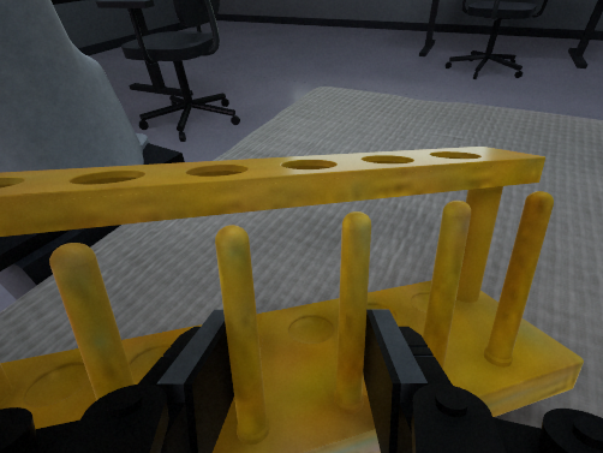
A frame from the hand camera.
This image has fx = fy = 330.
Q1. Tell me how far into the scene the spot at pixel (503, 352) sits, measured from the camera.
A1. 4.5 inches

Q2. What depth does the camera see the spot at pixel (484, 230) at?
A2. 5.5 inches

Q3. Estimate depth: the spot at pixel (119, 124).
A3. 11.6 inches

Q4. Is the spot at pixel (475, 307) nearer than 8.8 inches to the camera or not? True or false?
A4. True

